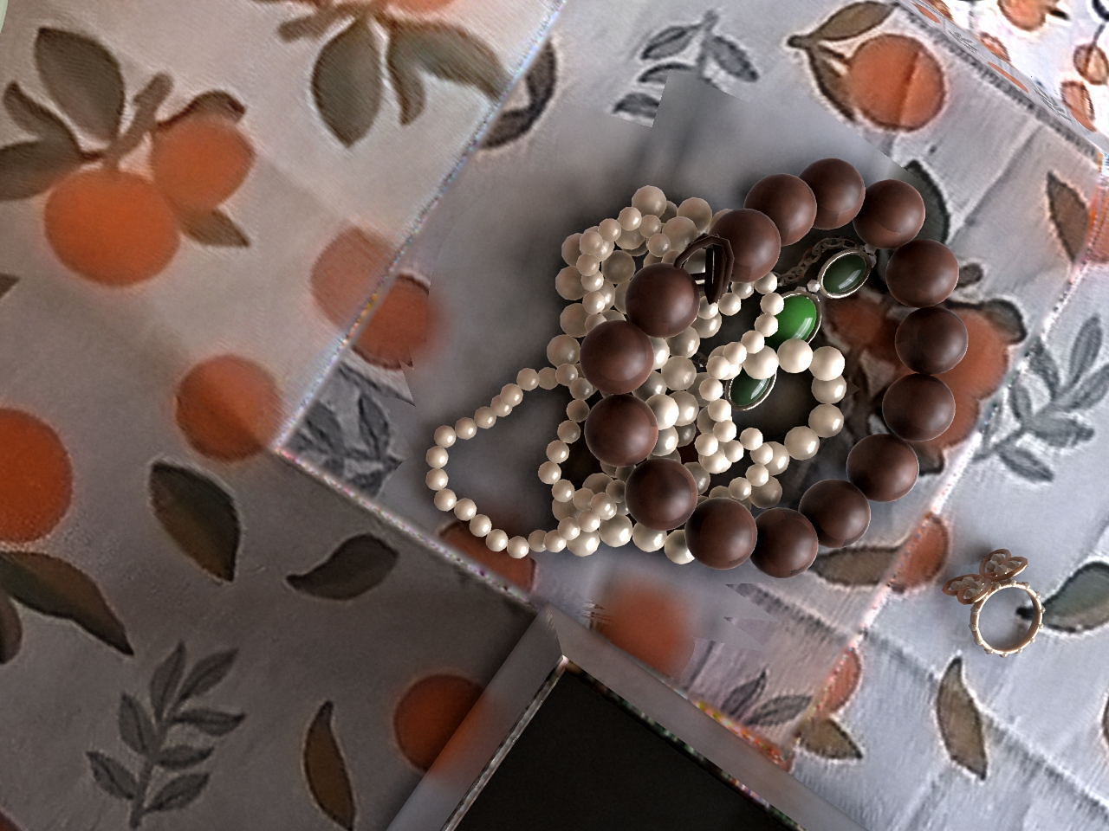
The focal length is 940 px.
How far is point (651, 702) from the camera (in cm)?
16.0
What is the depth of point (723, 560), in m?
0.184
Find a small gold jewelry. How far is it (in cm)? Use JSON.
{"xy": [1007, 567], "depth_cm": 19.9}
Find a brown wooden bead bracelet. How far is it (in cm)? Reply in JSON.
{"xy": [764, 230], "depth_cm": 17.9}
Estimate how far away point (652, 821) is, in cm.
19.8
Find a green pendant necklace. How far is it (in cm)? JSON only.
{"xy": [846, 264], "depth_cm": 20.2}
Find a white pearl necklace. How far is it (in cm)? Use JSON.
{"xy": [483, 416], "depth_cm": 19.9}
